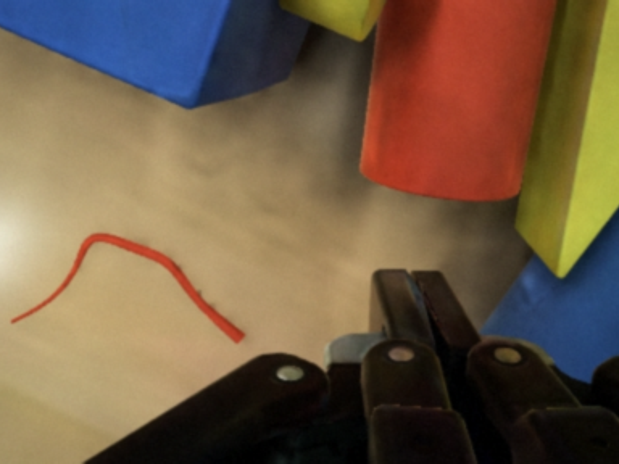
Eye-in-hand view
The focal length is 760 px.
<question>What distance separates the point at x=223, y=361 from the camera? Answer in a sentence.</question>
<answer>From the look of it, the point at x=223, y=361 is 219 millimeters from the camera.</answer>
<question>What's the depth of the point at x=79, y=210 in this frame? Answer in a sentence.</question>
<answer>The depth of the point at x=79, y=210 is 204 millimeters.</answer>
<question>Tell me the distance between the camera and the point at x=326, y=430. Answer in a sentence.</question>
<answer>From the look of it, the point at x=326, y=430 is 115 millimeters from the camera.</answer>
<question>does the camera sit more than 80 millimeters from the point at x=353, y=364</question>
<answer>yes</answer>
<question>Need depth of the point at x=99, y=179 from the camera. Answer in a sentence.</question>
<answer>The distance from the camera to the point at x=99, y=179 comes out to 202 millimeters.</answer>
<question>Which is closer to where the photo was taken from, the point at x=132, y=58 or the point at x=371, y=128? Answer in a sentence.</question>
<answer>In the comparison between the point at x=132, y=58 and the point at x=371, y=128, the closer to the camera is the point at x=132, y=58.</answer>
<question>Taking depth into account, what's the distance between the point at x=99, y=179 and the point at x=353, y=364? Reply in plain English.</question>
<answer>Straight-line distance, the point at x=99, y=179 to the point at x=353, y=364: 103 millimeters.</answer>
